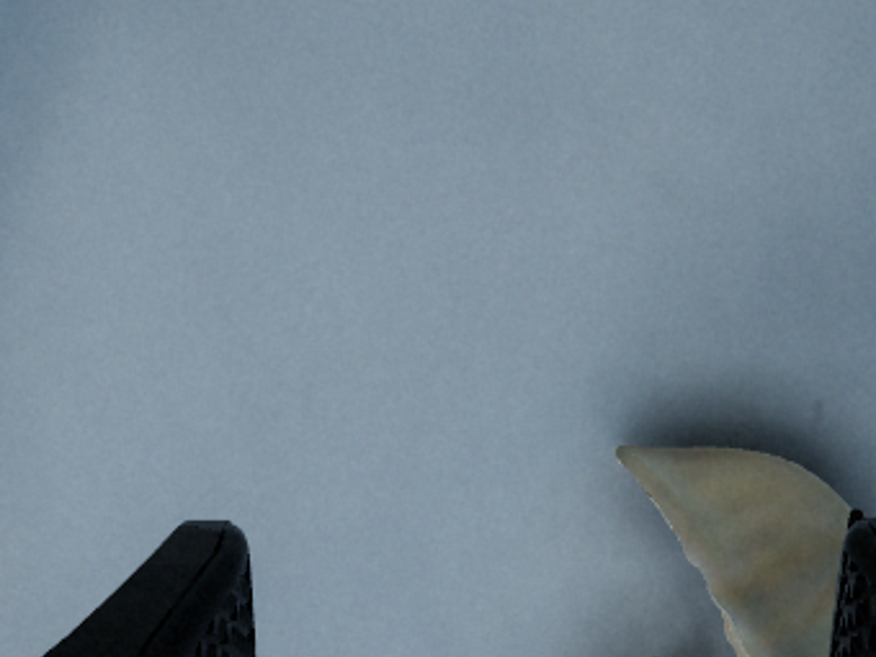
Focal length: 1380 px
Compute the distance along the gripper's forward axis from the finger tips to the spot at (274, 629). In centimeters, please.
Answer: About 5.3 centimeters
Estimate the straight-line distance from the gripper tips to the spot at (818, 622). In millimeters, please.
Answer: About 58 millimeters
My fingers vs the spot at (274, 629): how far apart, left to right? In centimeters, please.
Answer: Left: 3.2 centimeters
